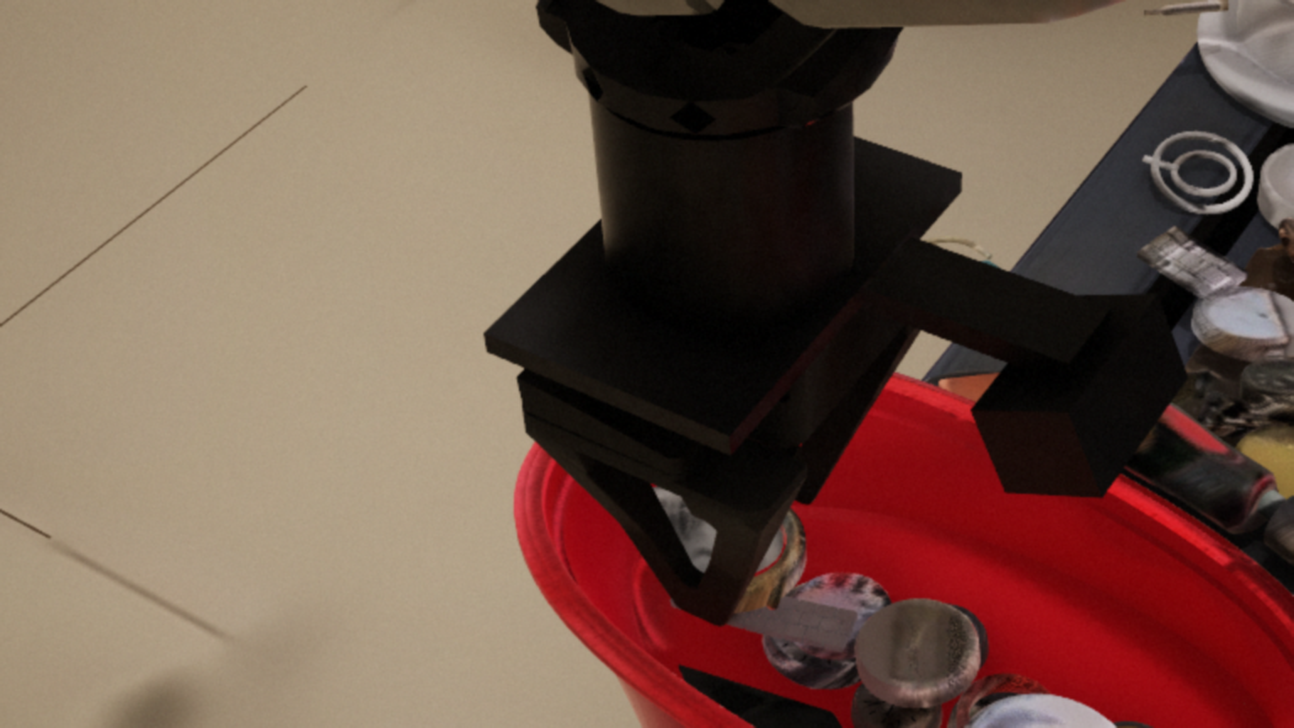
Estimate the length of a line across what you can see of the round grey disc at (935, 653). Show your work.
Actual span ≈ 3.2 cm
Edges: (854, 653), (980, 653)
Apparent span = 980 - 854 = 126 px
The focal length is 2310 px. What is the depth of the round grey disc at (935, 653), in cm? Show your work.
Distance from the camera = focal length × actual span / apparent span = 2310 × 3.2 / 126 = 58.7 cm
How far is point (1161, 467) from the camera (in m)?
0.664
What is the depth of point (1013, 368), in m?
0.490
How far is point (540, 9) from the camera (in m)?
0.491
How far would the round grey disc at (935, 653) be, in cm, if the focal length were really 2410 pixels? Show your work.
Distance from the camera = focal length × actual span / apparent span = 2410 × 3.2 / 126 = 61.2 cm
